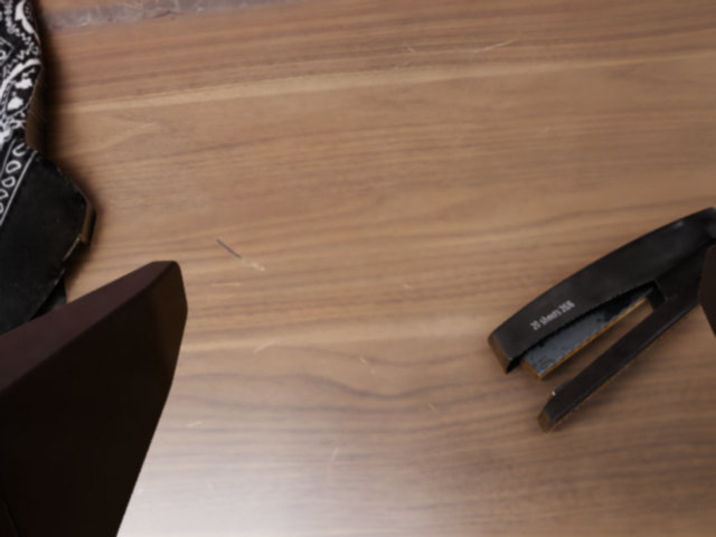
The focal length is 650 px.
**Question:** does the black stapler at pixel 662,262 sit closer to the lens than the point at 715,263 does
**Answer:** No

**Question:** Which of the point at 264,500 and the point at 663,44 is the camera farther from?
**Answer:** The point at 663,44

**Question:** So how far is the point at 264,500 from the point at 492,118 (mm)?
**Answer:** 275 mm

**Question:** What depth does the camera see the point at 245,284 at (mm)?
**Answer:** 405 mm

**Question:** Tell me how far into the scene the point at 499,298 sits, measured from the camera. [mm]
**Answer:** 390 mm

